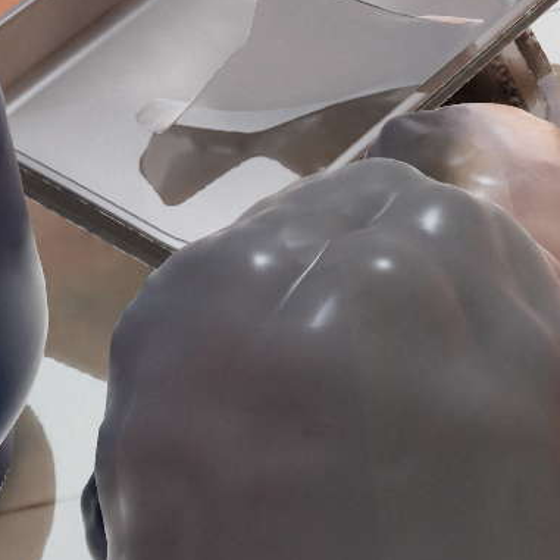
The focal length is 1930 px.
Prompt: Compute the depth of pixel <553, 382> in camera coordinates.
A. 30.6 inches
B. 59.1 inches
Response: A.

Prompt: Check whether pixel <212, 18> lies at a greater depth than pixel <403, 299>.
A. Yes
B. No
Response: A.

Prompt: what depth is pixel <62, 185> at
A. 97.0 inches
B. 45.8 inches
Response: B.

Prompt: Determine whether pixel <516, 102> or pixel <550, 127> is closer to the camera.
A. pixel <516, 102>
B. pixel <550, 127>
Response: B.

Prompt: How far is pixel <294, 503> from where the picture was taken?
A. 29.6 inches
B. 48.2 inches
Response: A.

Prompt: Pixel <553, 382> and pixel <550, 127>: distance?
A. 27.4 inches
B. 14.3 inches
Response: B.

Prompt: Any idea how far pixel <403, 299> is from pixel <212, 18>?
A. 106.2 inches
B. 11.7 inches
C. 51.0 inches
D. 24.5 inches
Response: D.

